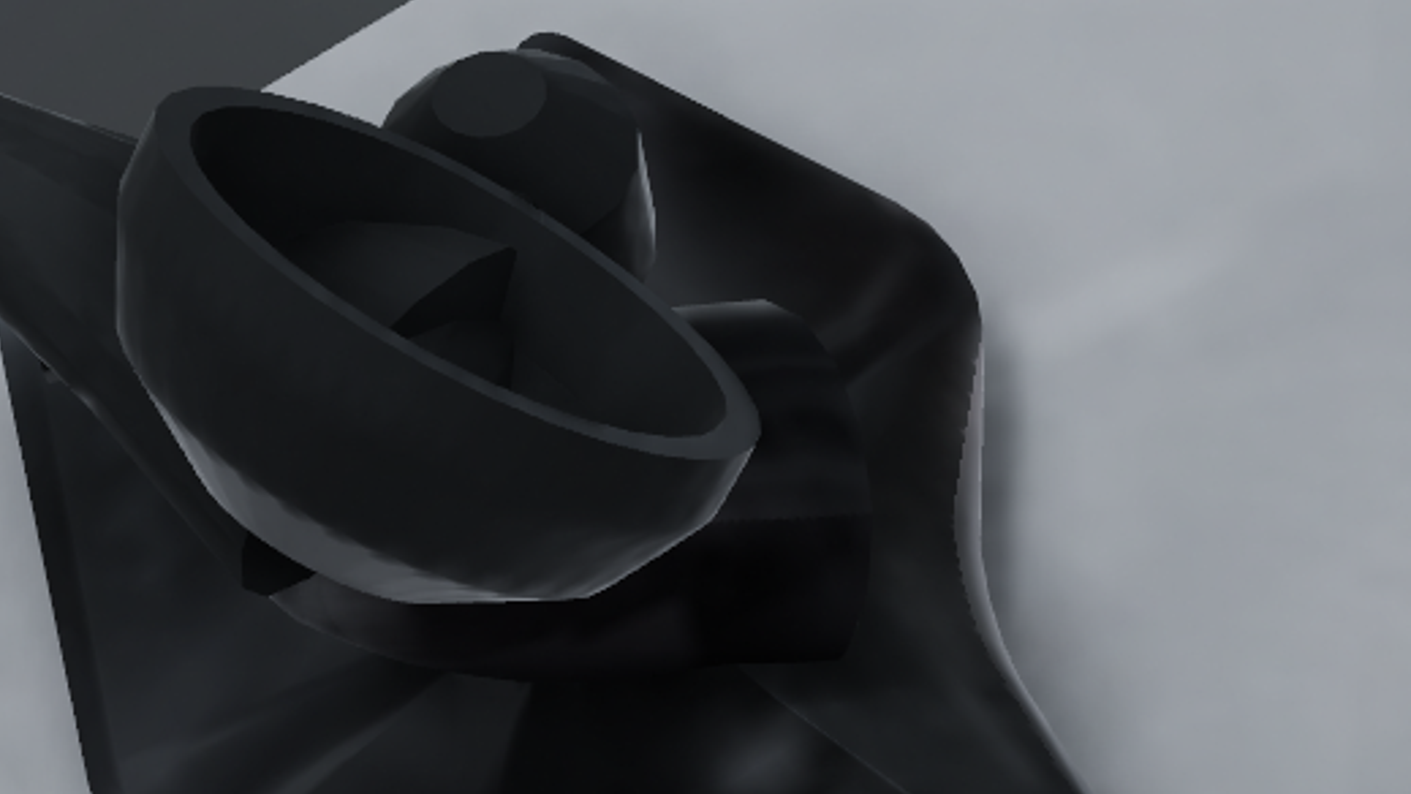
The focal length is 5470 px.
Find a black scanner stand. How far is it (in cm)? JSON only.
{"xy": [651, 403], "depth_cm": 46.7}
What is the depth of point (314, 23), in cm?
165.0
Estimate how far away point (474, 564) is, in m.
0.439
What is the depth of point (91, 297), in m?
0.465
